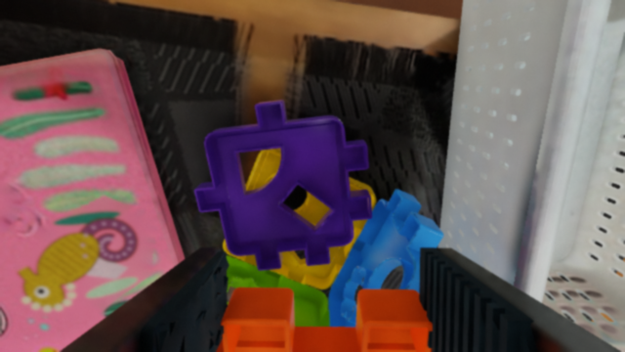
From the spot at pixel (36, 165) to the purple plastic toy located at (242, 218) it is 13.7 centimeters.
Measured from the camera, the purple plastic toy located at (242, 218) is 24.0 centimeters away.
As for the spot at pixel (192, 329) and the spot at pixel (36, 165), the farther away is the spot at pixel (36, 165).
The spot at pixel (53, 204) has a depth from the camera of 21.8 centimeters.
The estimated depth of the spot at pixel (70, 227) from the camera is 22.4 centimeters.
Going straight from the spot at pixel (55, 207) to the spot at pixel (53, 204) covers 0.2 centimeters.
